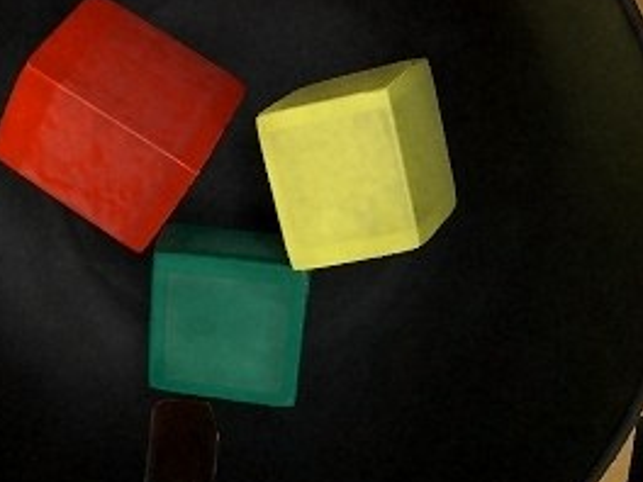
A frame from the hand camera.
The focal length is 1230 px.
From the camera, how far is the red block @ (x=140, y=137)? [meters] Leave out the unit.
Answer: 0.241
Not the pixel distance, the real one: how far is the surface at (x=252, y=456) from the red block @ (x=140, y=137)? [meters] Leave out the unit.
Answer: 0.089
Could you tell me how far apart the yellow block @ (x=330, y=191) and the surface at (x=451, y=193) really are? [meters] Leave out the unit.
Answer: 0.034
